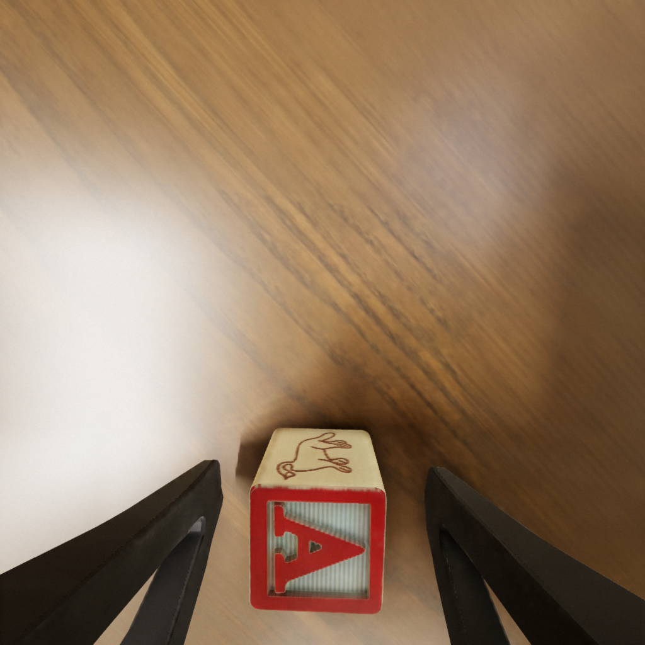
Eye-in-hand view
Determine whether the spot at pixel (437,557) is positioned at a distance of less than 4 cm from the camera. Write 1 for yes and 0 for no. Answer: 0
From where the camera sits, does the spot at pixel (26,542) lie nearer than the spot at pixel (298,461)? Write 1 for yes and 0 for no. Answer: 0
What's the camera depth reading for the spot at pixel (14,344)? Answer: 9.8 cm
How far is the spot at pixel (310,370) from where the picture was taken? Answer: 9.7 cm
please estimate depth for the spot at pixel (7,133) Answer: 9.2 cm
